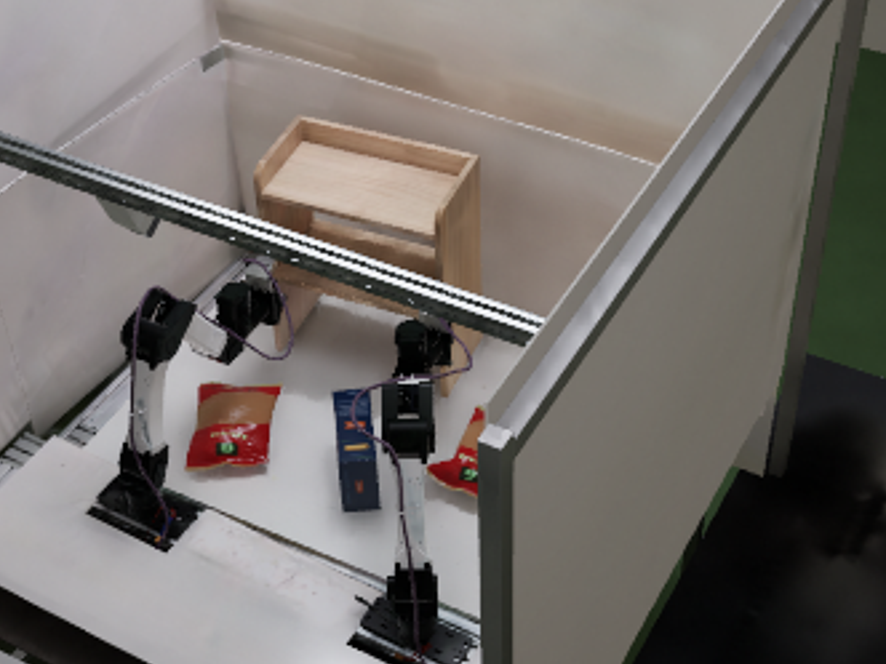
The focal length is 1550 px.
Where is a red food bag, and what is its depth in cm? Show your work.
Position in the image: (222, 430)
Opposite edges: (198, 420), (269, 432)
Apparent size = sqrt((269 - 198)^2 + (432 - 420)^2) = 72 px
Actual size: about 14.9 cm
Distance from the camera = focal length * actual size / apparent size = 1550 * 14.9 / 72 = 320.8 cm
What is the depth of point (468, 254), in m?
3.116
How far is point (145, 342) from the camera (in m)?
2.821
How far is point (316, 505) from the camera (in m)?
3.019
